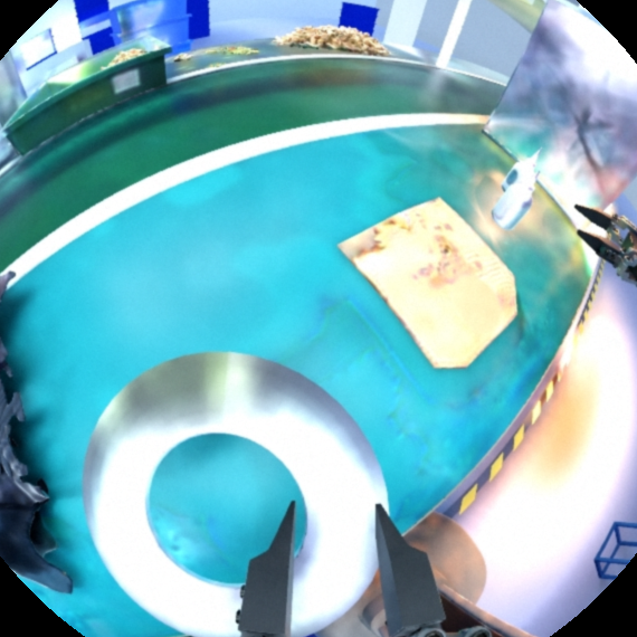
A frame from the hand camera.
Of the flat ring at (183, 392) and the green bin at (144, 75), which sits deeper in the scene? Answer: green bin
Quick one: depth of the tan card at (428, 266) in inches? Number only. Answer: 9.8
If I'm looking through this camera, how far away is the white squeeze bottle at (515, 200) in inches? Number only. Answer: 10.2
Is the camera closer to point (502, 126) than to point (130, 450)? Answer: Nope
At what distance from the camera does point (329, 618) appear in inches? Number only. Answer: 2.6
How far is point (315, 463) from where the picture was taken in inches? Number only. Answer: 3.9
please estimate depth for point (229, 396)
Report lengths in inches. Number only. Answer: 4.1
